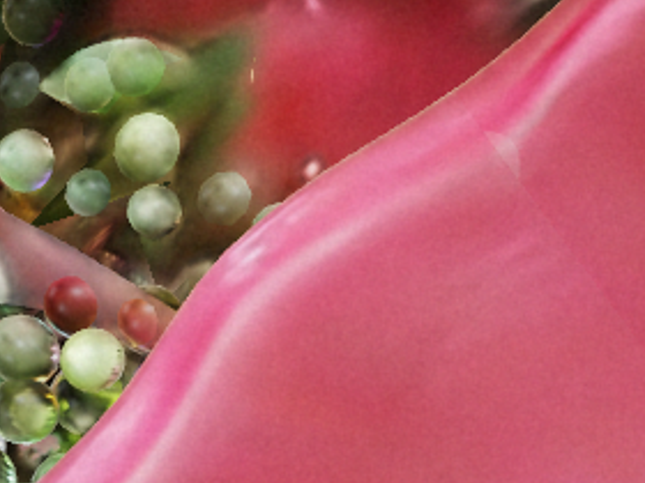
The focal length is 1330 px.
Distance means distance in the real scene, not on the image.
straight-line distance pixel [118, 182] to pixel [427, 31]	9.3 cm
straight-line distance pixel [399, 221] to pixel [24, 410]	15.7 cm
straight-line distance pixel [97, 279] to pixel [487, 458]	15.5 cm
